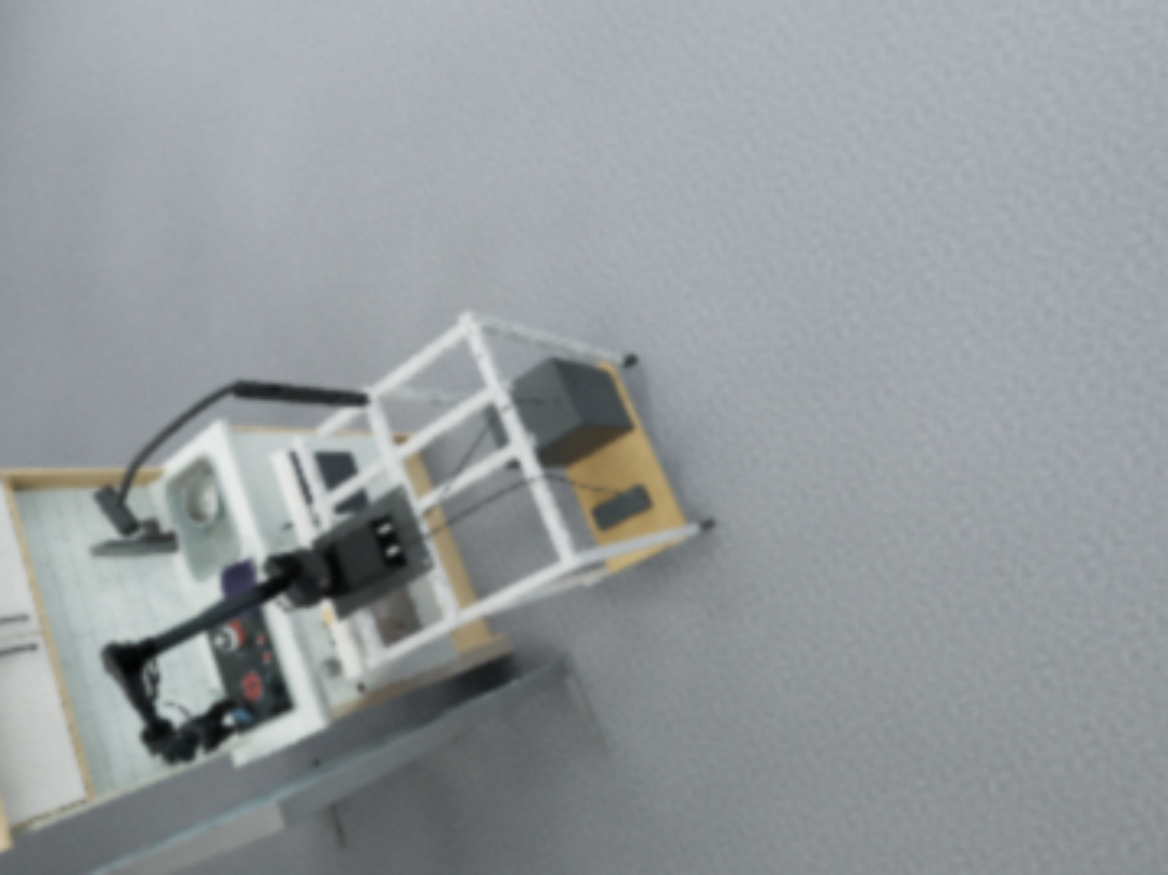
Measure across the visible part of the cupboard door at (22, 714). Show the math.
Physical span ~ 28.9 cm
Opposite edges: (4, 640), (47, 812)
Span in the image = sqrt((47 - 4)**2 + (812 - 640)**2) = 177 px
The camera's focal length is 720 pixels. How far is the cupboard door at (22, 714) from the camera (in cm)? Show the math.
Distance from the camera = focal length * physical span / span in the image = 720 * 28.9 / 177 = 117.6 cm
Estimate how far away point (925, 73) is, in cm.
146.7
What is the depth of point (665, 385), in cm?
173.1
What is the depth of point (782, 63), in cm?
159.6
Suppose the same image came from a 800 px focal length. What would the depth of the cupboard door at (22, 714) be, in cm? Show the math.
Distance from the camera = focal length * physical span / span in the image = 800 * 28.9 / 177 = 130.6 cm
